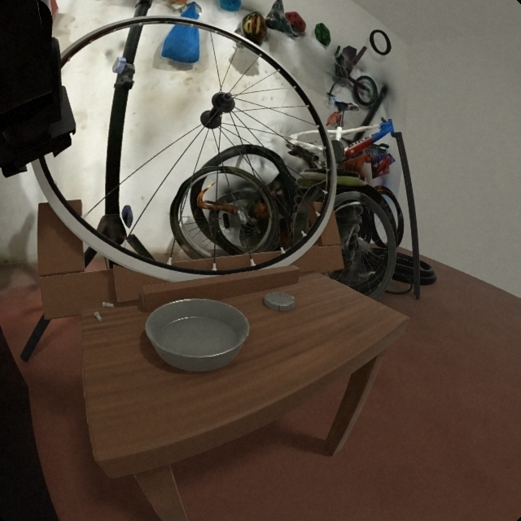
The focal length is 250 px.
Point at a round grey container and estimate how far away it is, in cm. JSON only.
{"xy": [219, 330], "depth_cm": 25.3}
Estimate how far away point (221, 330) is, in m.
0.252
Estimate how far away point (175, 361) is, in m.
0.188
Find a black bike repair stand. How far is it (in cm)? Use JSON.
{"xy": [122, 87], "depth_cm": 50.6}
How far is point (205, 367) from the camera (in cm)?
19.5
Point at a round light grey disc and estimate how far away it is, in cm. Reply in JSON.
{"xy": [272, 299], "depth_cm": 33.0}
